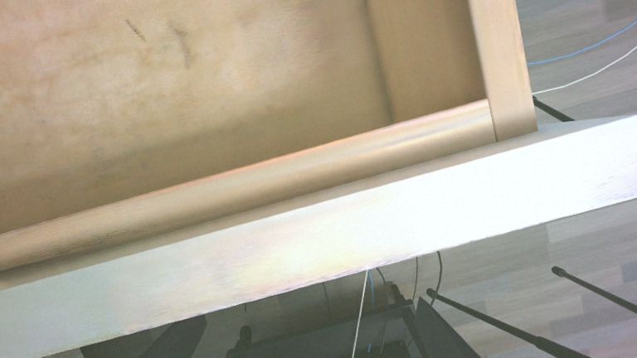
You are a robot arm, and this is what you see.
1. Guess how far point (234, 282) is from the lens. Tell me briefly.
Somewhere near 6.5 cm.
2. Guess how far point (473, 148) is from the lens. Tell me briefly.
Somewhere near 7.7 cm.
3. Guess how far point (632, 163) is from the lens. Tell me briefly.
Somewhere near 6.2 cm.
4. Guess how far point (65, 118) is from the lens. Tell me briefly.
Somewhere near 16.1 cm.
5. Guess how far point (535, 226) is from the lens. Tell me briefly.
Somewhere near 91.0 cm.
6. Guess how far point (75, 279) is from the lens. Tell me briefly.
Somewhere near 6.4 cm.
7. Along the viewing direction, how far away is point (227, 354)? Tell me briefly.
82.8 cm from the camera.
